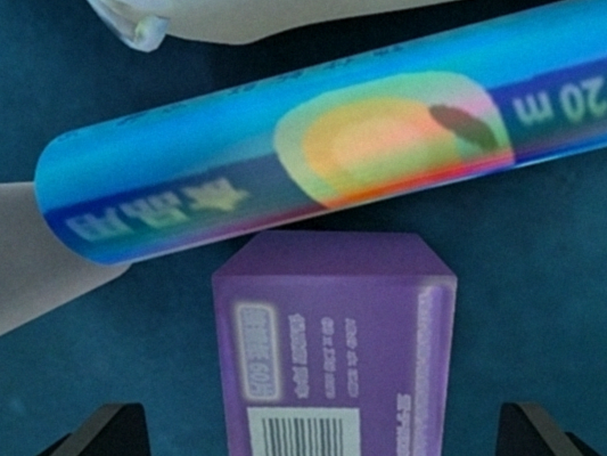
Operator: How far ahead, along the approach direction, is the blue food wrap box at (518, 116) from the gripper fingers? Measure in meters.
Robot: 0.009 m
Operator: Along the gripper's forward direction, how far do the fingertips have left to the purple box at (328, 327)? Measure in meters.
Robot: 0.007 m
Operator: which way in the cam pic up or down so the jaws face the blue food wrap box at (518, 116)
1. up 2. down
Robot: 1. up
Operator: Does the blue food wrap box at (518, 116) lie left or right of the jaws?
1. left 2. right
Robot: 2. right
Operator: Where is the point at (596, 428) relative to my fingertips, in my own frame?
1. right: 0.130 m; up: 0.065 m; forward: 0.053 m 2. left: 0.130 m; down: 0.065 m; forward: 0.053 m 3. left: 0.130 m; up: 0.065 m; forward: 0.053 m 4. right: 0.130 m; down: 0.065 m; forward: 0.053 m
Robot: 4. right: 0.130 m; down: 0.065 m; forward: 0.053 m
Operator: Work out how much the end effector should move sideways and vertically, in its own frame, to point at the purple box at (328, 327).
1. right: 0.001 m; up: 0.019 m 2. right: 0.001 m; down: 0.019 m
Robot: 1. right: 0.001 m; up: 0.019 m
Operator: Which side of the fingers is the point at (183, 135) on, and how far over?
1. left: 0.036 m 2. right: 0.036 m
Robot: 1. left: 0.036 m
